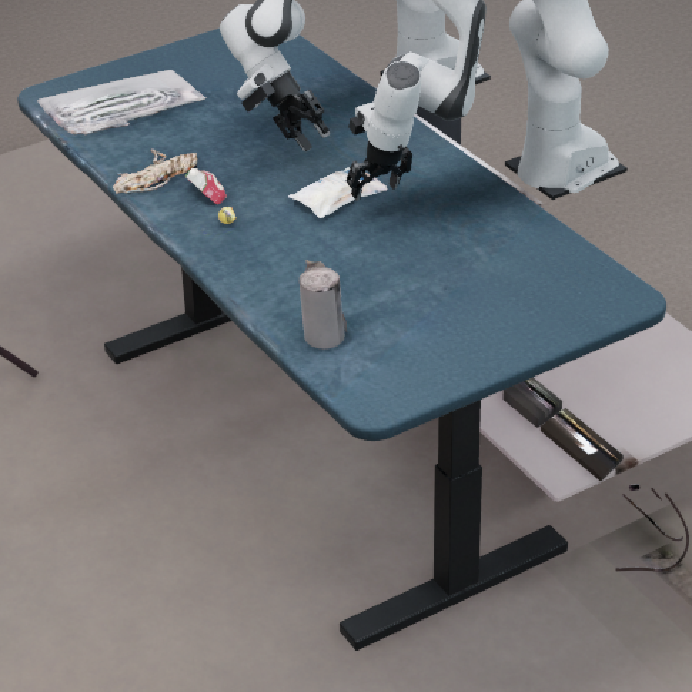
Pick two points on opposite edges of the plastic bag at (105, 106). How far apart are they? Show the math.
Physical size ≈ 35.0 cm
Edge pixels: (52, 118), (193, 87)
Size in the image = √((193 − 52)² + (118 − 87)²) = 144 px
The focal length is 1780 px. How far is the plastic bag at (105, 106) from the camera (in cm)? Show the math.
Distance = focal length × physical size / size in the image = 1780 × 35.0 / 144 = 432.6 cm
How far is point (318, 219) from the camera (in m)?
3.795
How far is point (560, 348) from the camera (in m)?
3.382
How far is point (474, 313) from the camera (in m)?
3.490
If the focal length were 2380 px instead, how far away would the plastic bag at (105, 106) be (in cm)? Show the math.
Distance = focal length × physical size / size in the image = 2380 × 35.0 / 144 = 578.5 cm
